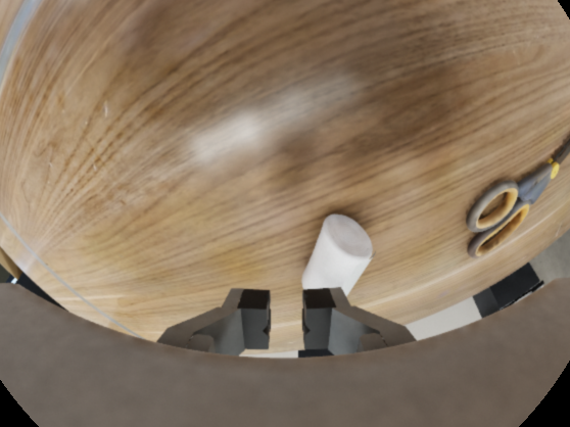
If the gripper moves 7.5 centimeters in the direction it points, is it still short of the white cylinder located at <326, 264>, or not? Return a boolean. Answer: false
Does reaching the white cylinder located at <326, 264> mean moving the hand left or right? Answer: right
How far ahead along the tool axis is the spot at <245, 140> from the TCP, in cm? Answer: 2.4 centimeters
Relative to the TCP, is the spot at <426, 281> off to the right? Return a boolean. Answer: true
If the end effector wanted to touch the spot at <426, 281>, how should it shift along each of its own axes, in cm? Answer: 13.6 centimeters to the right, 4.7 centimeters down, 9.7 centimeters forward
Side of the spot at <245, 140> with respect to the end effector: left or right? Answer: left
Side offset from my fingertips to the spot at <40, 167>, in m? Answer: 0.192 meters to the left
